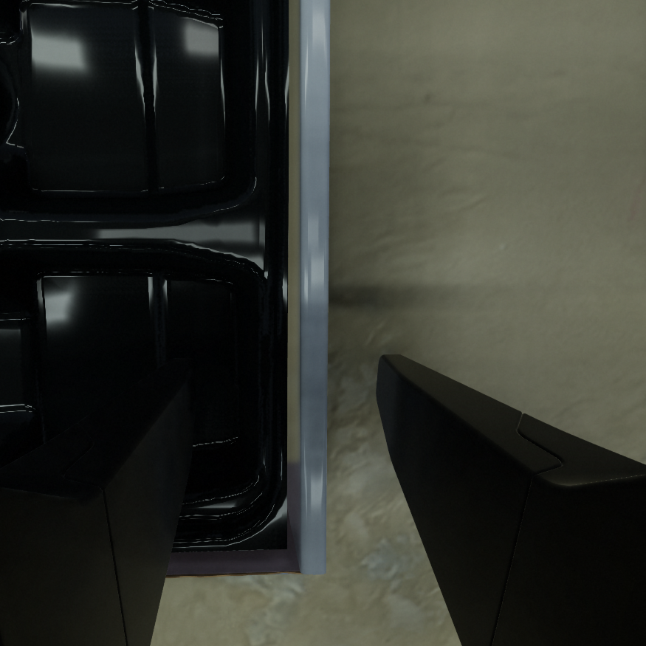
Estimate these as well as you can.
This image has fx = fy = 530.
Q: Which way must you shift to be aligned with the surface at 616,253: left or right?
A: right
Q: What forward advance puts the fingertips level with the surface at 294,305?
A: 2.4 cm
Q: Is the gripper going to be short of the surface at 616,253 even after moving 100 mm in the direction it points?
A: no
